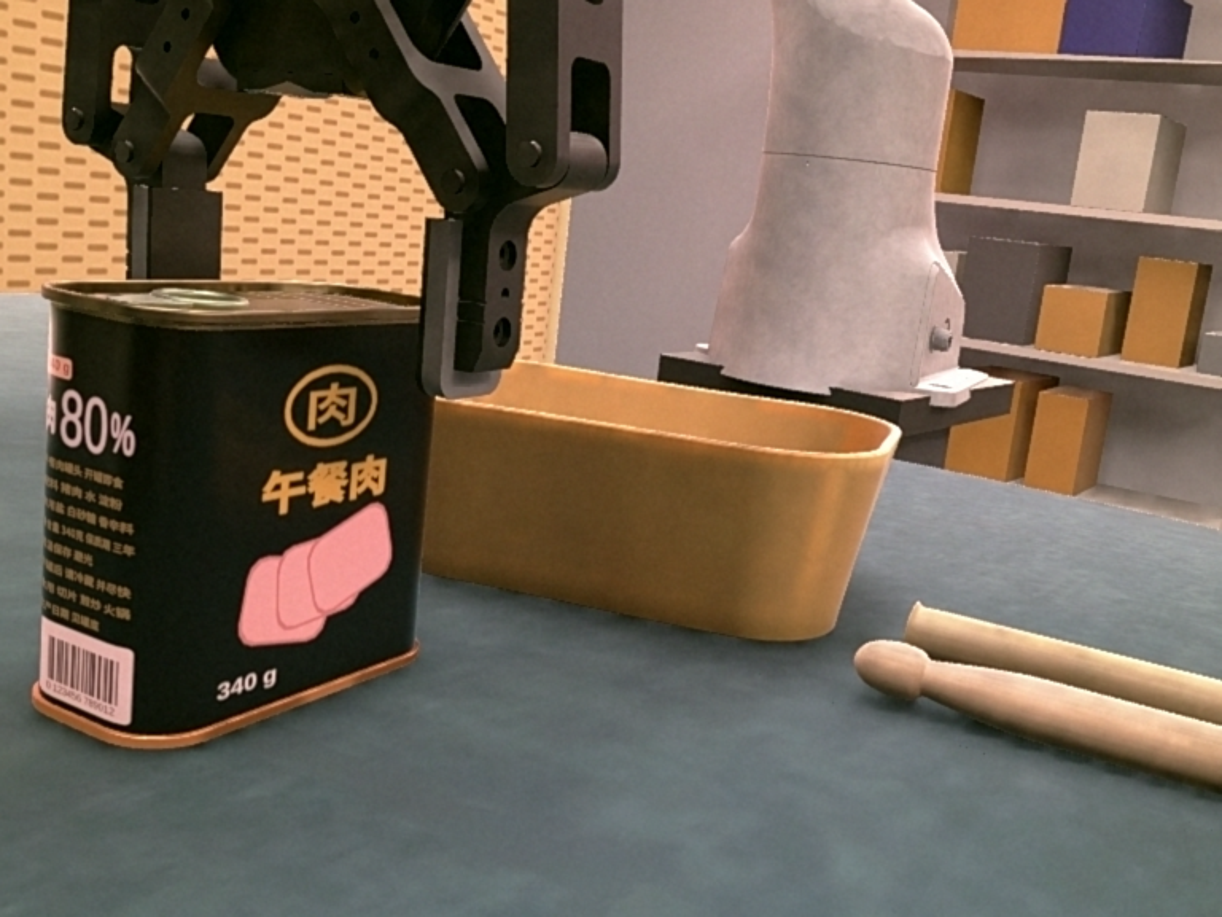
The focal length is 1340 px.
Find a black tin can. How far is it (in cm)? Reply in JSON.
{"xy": [210, 425], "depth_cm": 26.6}
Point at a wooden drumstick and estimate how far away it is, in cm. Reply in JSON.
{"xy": [915, 677], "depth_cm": 33.9}
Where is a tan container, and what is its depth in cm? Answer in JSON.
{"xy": [570, 513], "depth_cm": 38.9}
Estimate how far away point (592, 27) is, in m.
0.26
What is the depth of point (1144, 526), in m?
0.60
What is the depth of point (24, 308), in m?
0.91
